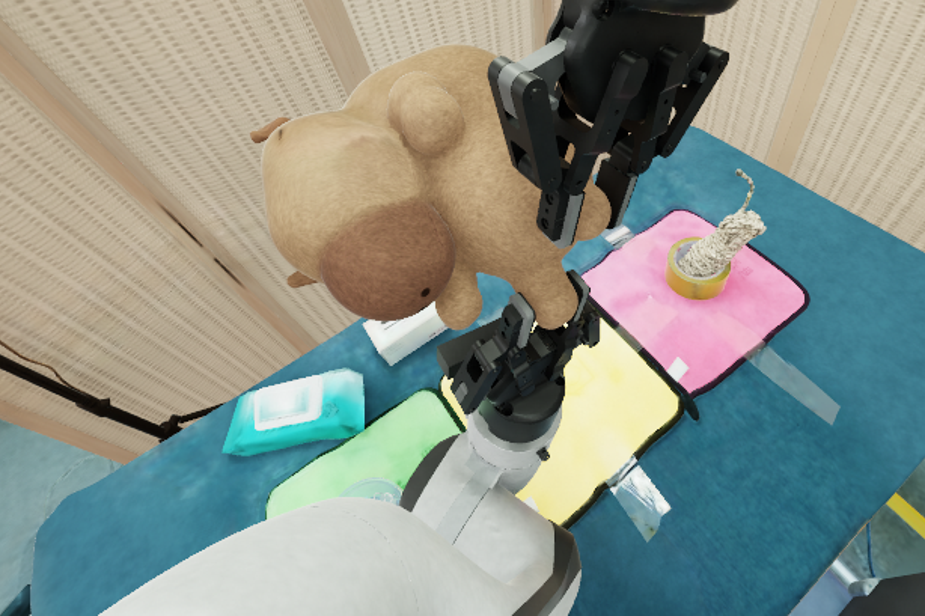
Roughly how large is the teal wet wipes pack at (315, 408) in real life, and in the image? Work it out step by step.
Actual size: about 21.2 cm
Edge pixels: (230, 424), (364, 399)
Size in pixels = sqrt((364 - 230)^2 + (424 - 399)^2) = 136 px
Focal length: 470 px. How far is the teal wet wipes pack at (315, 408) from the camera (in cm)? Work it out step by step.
Distance from the camera = focal length * actual size / size in pixels = 470 * 21.2 / 136 = 73.3 cm
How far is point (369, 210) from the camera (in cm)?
24.8
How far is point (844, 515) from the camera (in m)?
0.592
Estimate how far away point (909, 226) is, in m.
1.322
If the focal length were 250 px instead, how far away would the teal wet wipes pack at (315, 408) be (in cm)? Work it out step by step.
Distance from the camera = focal length * actual size / size in pixels = 250 * 21.2 / 136 = 39.0 cm
